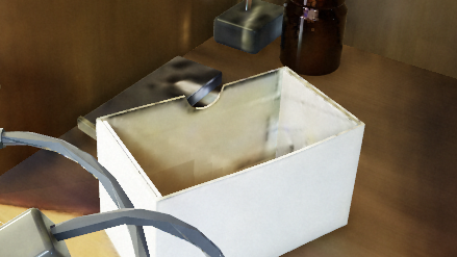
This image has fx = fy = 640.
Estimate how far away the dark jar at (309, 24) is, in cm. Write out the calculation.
Real size ~ 5.9 cm
Endpoints: (282, 22), (345, 28)
Size in the image = sqrt((345 - 282)**2 + (28 - 22)**2) = 63 px
Distance = focal length * real size / size in the image = 640 * 5.9 / 63 = 59.9 cm
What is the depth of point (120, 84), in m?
0.56
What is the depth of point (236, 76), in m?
0.60
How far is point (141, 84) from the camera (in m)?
0.55
